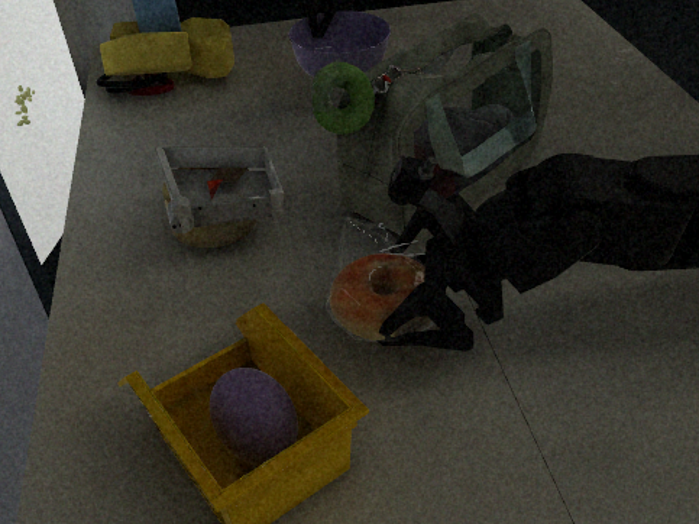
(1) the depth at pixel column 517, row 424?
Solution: 58.2 cm
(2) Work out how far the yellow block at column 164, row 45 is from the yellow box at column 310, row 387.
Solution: 60.8 cm
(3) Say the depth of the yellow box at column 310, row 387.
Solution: 54.9 cm
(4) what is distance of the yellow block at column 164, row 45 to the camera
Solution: 96.3 cm
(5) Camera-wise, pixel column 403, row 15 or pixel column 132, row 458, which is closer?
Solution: pixel column 132, row 458
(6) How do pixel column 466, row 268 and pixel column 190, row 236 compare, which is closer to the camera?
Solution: pixel column 466, row 268
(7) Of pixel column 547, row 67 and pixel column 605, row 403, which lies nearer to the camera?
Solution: pixel column 605, row 403
